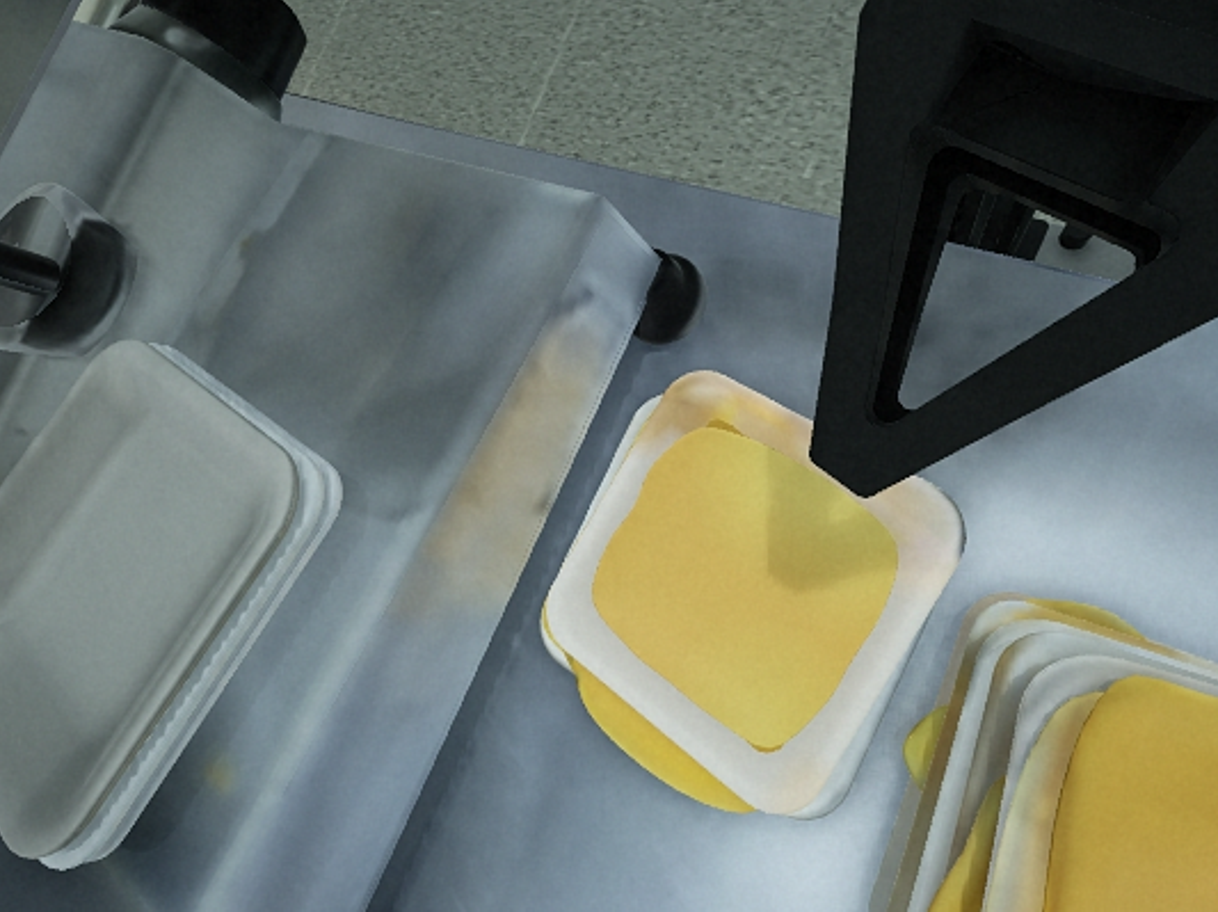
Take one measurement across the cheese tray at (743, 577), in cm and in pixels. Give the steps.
Actual size ≈ 12.3 cm
Opposite edges: (601, 500), (891, 674)
Apparent size = √((891 − 601)² + (674 − 500)²) = 338 px
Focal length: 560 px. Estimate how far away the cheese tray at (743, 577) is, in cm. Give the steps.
Depth = focal length × actual size / apparent size = 560 × 12.3 / 338 = 20.4 cm
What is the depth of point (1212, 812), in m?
0.12
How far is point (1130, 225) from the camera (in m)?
0.10
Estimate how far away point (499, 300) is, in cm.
20.2
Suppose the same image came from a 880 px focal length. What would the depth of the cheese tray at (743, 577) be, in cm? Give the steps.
Depth = focal length × actual size / apparent size = 880 × 12.3 / 338 = 32.0 cm
